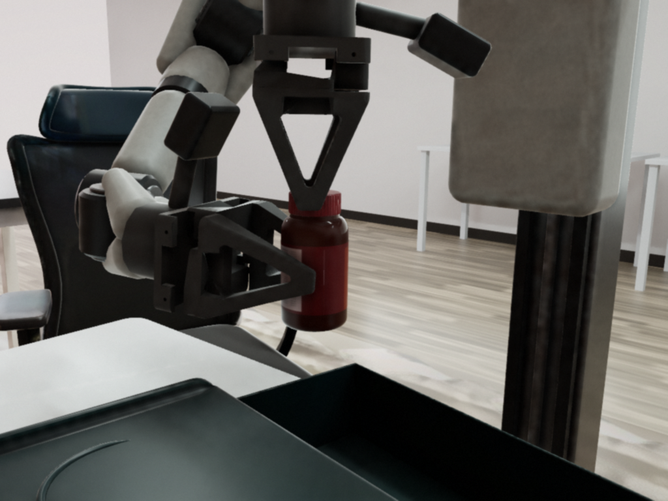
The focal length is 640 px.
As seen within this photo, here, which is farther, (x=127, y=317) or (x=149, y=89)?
(x=149, y=89)

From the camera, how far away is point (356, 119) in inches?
14.75

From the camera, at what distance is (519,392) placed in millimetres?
842

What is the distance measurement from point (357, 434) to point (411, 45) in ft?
0.905

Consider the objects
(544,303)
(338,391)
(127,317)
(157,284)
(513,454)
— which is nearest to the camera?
(513,454)

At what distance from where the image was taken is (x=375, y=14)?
0.389 meters

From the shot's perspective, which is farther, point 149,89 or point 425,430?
point 149,89

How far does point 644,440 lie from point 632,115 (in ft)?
5.132

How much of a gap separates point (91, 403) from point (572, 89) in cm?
51.8

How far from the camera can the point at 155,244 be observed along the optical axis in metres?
0.412

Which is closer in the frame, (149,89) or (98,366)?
(98,366)

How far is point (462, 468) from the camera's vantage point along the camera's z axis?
0.397m

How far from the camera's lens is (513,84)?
0.650 metres

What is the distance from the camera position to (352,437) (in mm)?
470

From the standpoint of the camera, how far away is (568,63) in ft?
2.006

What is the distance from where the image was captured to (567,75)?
0.614 m

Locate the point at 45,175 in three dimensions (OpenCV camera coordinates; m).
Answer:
(-0.693, -0.181, 1.543)

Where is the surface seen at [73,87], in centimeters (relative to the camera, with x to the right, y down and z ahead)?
(-66.9, -41.8, 164.6)

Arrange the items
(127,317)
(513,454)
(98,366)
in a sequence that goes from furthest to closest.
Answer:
(127,317) > (98,366) > (513,454)

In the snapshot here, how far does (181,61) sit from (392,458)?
0.470 m

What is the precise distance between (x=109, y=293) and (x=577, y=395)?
1125 mm

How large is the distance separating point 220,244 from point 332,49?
0.138 meters

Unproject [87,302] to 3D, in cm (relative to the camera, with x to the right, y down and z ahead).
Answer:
(-58.0, 12.2, 150.5)
